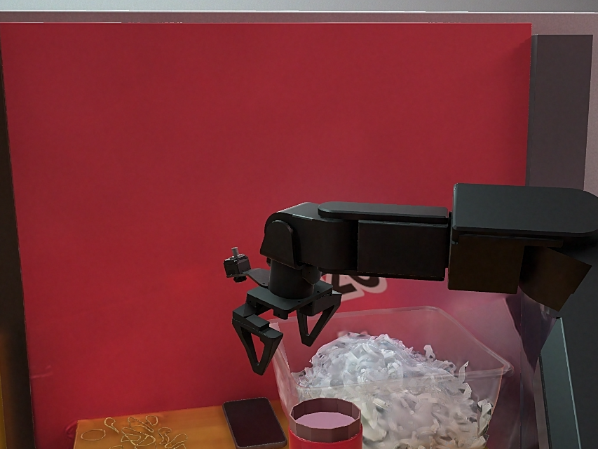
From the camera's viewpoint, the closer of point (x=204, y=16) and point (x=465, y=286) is point (x=465, y=286).
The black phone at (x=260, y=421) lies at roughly 119.2 cm from the camera.
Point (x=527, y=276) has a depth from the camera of 84.4 cm.
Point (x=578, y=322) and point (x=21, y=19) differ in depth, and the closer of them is point (x=578, y=322).
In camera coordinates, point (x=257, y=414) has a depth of 121.7 cm.
